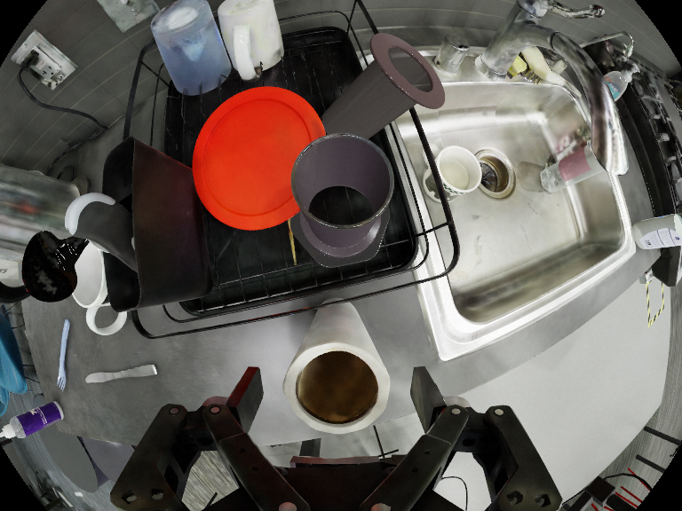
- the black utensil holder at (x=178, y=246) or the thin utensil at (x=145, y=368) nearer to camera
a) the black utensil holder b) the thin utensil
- a)
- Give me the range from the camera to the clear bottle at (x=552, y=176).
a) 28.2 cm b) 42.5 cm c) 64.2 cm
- b)
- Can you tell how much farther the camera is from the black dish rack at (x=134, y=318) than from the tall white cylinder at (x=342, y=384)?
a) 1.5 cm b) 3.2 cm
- b)
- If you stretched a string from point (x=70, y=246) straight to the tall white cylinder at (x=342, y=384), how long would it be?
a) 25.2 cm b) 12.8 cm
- a)
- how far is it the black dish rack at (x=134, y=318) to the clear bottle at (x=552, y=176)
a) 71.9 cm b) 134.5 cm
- a)
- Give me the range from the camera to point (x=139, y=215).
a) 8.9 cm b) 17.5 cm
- b)
